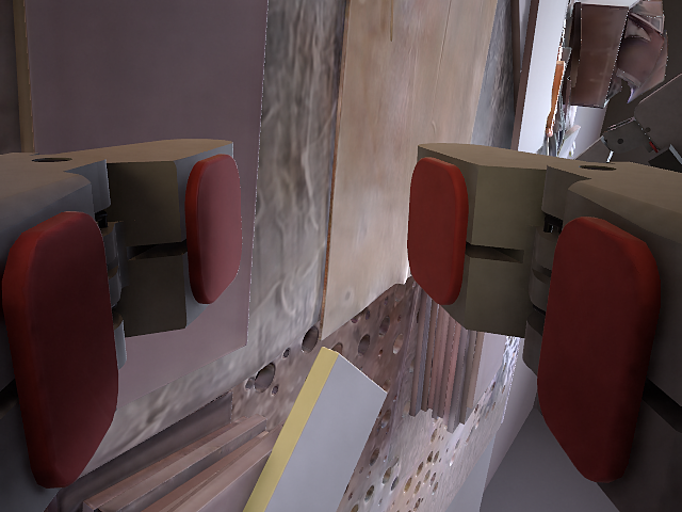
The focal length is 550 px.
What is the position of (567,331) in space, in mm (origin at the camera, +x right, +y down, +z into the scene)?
(30, 10, 72)

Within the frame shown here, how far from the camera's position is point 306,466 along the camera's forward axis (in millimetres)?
309

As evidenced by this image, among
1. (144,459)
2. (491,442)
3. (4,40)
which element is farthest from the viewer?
(491,442)

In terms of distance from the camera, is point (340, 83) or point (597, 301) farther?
point (340, 83)

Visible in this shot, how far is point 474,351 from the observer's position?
72.7 centimetres

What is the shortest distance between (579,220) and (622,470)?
0.03m

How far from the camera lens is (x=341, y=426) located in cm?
33.5

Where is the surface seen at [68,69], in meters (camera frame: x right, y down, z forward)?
(-0.100, -0.068, 0.200)

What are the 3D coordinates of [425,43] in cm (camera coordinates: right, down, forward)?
(6.9, -17.2, 44.3)

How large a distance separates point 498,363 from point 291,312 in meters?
0.54

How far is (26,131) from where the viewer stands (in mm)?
197

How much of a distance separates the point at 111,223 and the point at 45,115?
0.13m

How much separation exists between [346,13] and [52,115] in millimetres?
208

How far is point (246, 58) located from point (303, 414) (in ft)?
0.62

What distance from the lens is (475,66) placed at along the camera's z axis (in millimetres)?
543

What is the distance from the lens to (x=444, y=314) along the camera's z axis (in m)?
0.73

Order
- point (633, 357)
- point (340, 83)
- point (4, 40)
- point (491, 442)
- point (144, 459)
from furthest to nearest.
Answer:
point (491, 442)
point (340, 83)
point (144, 459)
point (4, 40)
point (633, 357)

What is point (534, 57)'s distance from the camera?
0.64 meters

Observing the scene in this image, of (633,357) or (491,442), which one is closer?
(633,357)

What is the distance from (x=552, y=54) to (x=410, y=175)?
35.7cm

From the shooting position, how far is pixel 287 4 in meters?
0.30

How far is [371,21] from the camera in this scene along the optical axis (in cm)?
36.6

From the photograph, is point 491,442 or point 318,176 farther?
point 491,442
